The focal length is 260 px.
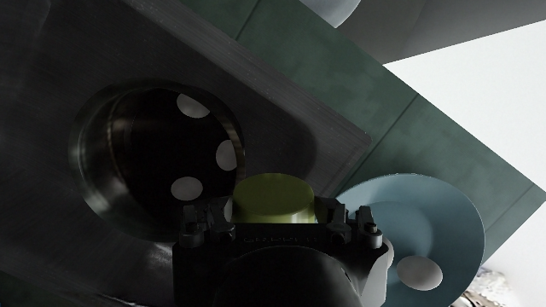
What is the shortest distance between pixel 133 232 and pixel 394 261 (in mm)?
371

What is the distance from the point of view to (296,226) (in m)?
0.13

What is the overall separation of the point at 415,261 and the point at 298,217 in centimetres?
24.2

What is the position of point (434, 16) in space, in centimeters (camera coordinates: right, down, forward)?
(67.5, -57.2, 107.2)

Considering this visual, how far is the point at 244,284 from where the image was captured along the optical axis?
0.226ft

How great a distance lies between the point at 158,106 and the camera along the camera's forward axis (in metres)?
0.43

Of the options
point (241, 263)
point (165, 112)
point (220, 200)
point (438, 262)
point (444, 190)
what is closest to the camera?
point (241, 263)

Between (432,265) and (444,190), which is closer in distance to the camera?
(444,190)

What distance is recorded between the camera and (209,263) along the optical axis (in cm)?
9.7

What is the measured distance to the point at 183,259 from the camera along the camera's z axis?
100 millimetres

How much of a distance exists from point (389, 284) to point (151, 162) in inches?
17.03

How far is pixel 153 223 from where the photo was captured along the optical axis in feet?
1.27

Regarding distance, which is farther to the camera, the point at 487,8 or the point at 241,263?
the point at 487,8

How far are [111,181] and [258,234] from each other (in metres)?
0.36

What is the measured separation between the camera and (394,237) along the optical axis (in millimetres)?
350

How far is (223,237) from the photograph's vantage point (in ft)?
0.35

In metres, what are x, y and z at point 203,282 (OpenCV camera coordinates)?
(-0.025, 0.047, 0.094)
